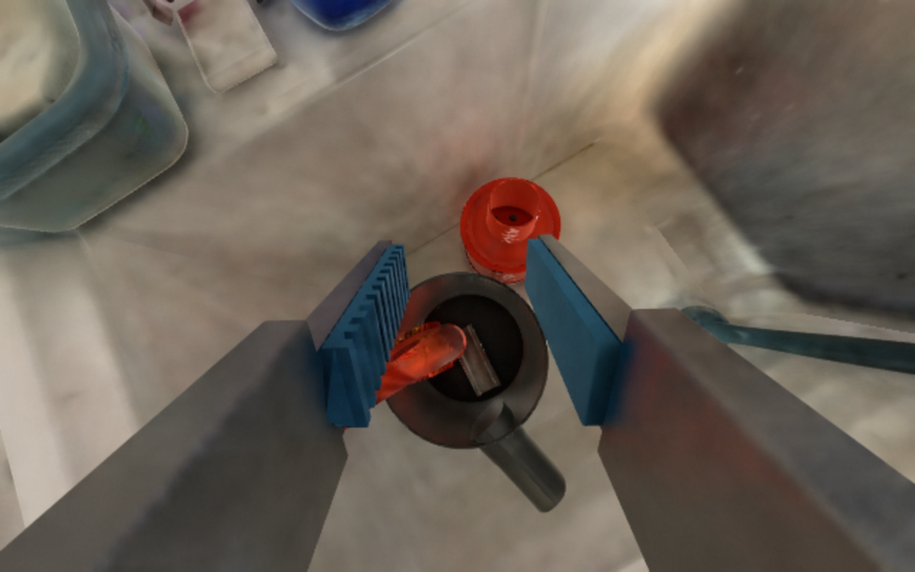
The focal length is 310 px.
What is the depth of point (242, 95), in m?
0.182
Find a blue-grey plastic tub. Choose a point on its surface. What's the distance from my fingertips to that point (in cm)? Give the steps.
Where the fingertips would meet: pixel (465, 266), depth ≈ 8.8 cm
Blue-grey plastic tub: pixel (70, 185), depth ≈ 15.3 cm
Ahead = object depth - fingertip depth = 15.3 - 8.8 = 6.5 cm
Right of the fingertips ≈ -19.6 cm
Down from the fingertips ≈ -4.5 cm
Straight-line distance = √(ahead² + right² + down²) = √(6.5² + (-19.6)² + (-4.5)²) = 21.1 cm
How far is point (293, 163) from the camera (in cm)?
21.3
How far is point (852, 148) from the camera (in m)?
0.231
